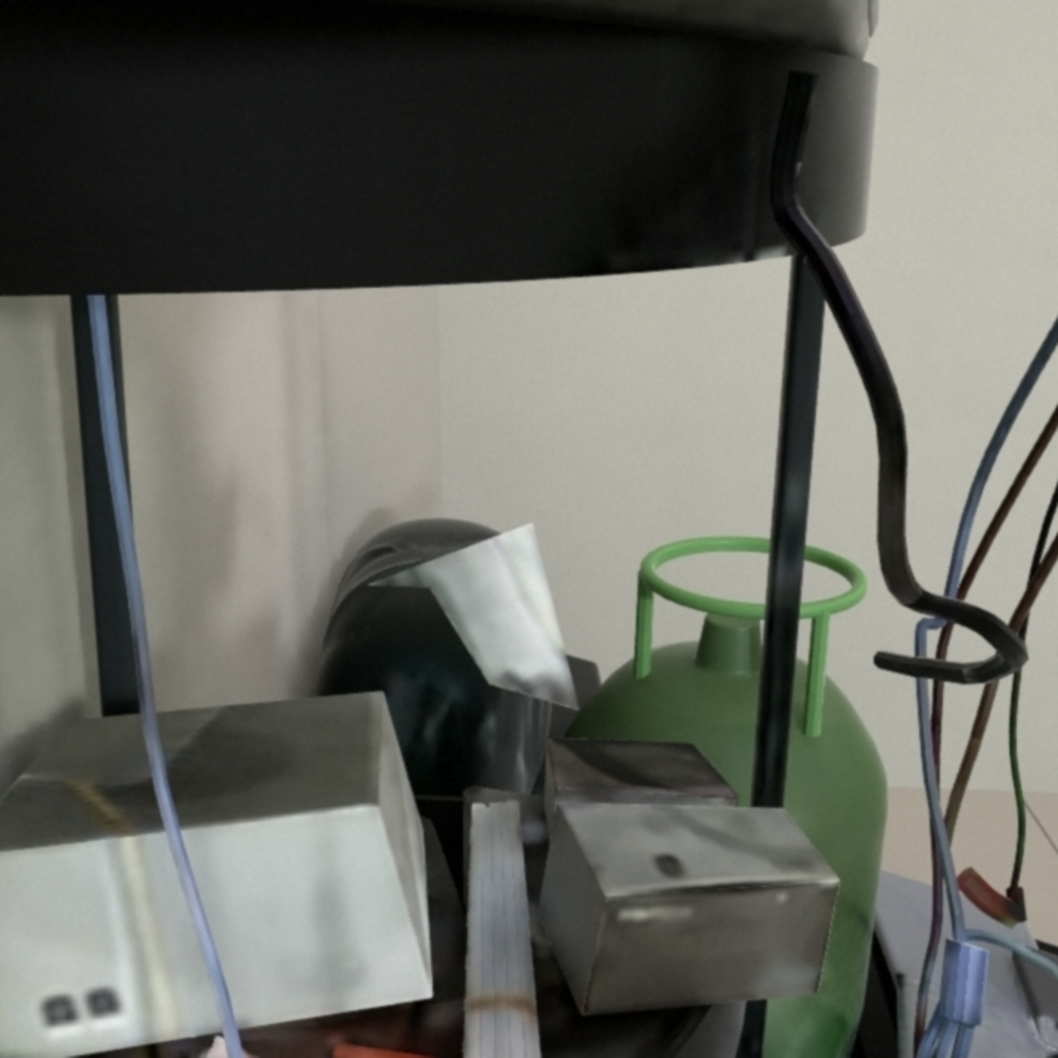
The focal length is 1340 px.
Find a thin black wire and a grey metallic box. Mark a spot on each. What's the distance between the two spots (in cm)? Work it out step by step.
Thin black wire: pixel (1057, 495), depth ≈ 45.8 cm
Grey metallic box: pixel (601, 914), depth ≈ 38.4 cm
Difference in the image plane ≈ 19.8 cm
Depth difference = 45.8 - 38.4 = 7.4 cm
Distance = √(difference in the image plane² + depth difference²) = √(19.8² + 7.4²) = 21.1 cm
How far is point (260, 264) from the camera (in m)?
0.219
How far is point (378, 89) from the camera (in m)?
0.222
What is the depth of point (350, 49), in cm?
21.8
